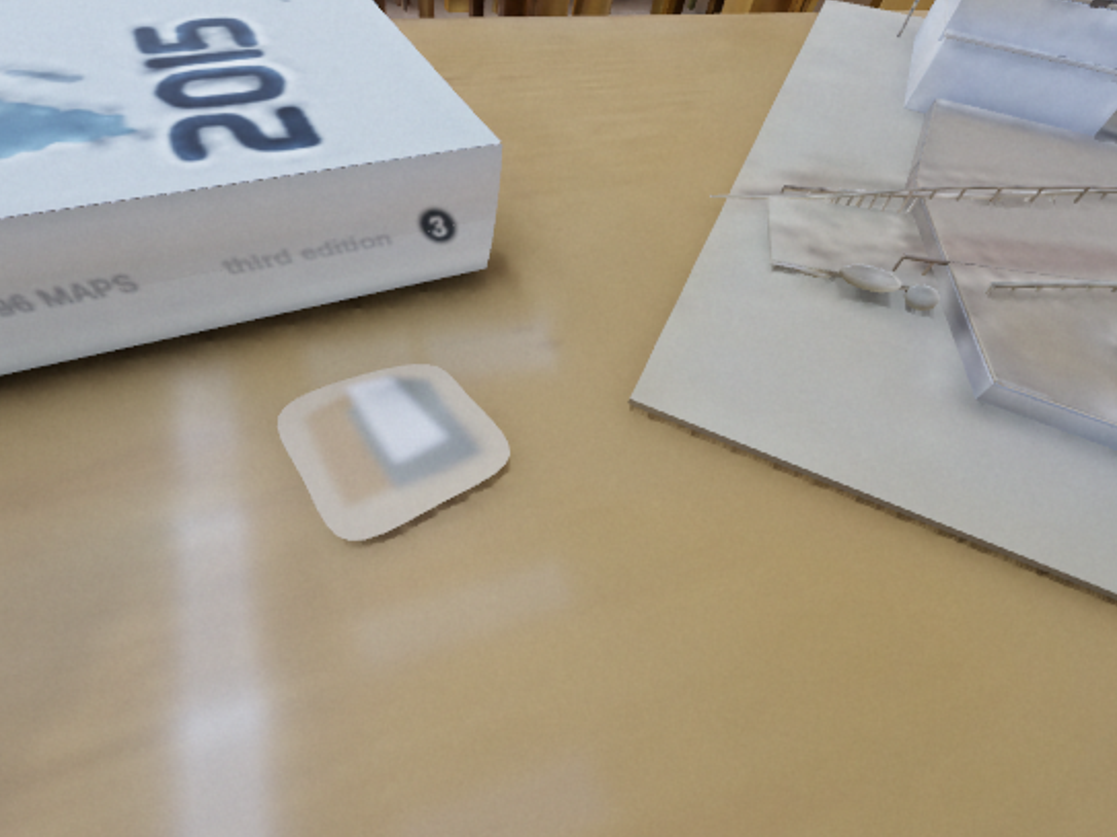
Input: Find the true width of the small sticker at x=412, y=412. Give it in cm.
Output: about 3.5 cm
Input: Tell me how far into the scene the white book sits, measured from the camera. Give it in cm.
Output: about 10.2 cm
